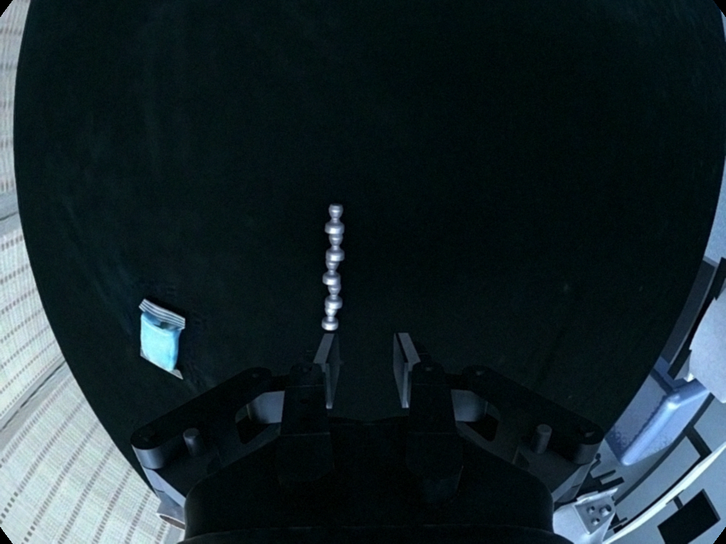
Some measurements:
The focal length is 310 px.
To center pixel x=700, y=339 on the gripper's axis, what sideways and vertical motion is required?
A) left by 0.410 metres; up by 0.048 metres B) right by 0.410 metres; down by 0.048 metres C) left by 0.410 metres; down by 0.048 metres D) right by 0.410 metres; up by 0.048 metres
B
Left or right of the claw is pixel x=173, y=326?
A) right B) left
B
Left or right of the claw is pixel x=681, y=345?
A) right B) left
A
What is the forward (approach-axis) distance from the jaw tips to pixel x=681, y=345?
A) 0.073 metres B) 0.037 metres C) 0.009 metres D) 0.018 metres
A
